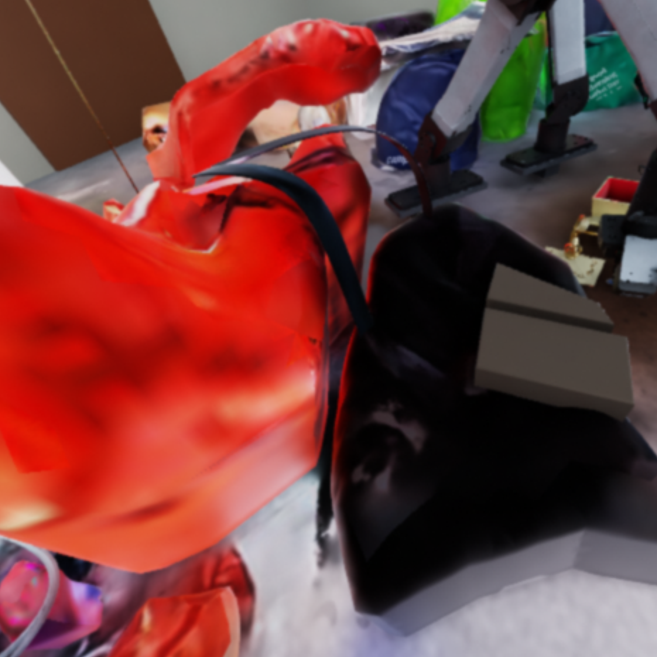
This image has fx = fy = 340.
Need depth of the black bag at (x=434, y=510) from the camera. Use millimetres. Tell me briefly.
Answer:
210 mm.
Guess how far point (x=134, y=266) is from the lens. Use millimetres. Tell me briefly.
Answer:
Its depth is about 180 mm.
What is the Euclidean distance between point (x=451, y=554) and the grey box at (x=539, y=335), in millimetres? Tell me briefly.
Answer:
159 mm or so.
